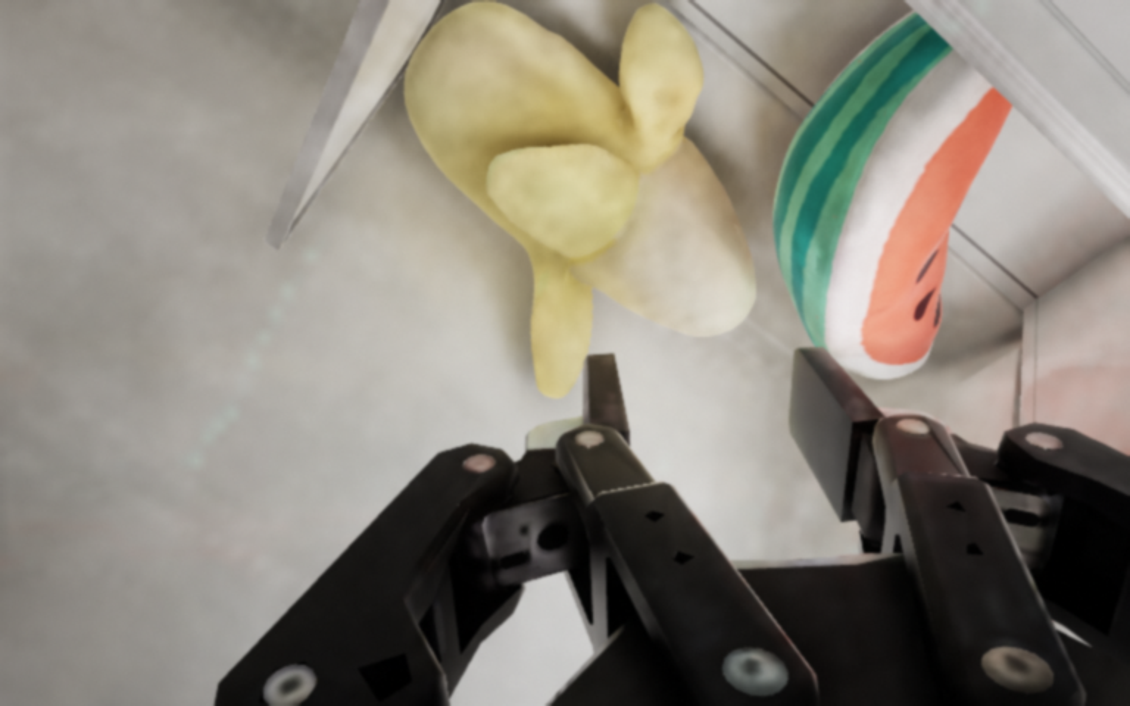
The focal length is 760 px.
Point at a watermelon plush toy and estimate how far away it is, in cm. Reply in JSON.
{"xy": [868, 305], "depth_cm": 19.9}
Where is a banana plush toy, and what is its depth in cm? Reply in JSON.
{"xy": [498, 124], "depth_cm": 20.5}
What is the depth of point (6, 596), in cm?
16.9
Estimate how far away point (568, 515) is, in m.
0.125
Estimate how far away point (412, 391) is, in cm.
23.1
